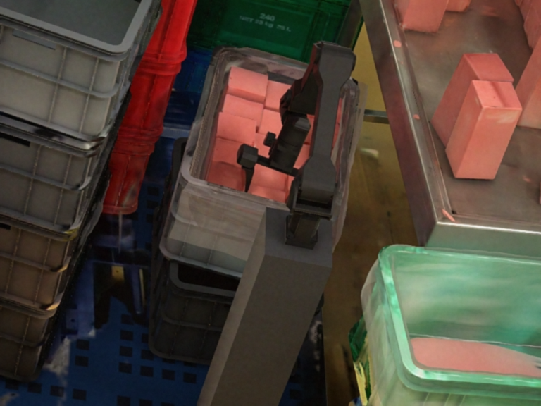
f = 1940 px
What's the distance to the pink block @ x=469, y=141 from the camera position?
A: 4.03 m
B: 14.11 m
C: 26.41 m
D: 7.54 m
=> A: 4.03 m
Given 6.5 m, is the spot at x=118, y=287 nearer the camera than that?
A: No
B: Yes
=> B: Yes
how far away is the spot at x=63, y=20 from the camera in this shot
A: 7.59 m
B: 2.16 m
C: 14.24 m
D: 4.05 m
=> D: 4.05 m
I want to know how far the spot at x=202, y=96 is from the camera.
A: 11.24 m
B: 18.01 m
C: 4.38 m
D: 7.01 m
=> C: 4.38 m
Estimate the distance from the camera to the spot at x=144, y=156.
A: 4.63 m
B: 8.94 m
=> A: 4.63 m
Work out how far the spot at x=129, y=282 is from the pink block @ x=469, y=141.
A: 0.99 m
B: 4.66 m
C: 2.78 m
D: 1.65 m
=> A: 0.99 m
